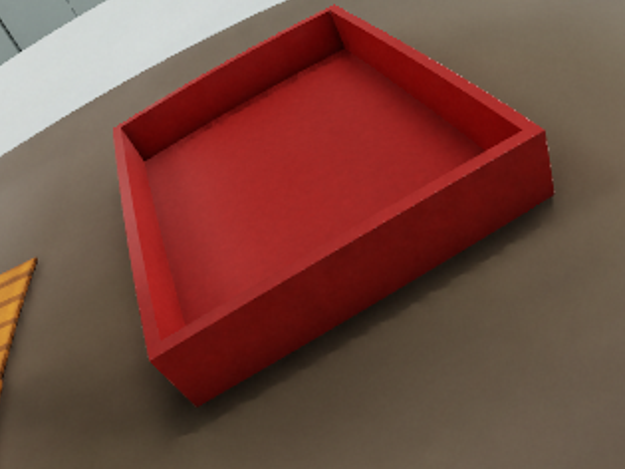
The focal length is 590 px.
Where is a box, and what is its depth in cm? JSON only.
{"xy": [219, 243], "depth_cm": 36.4}
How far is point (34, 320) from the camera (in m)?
0.391
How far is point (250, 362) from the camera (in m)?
0.283
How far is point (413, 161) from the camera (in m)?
0.352
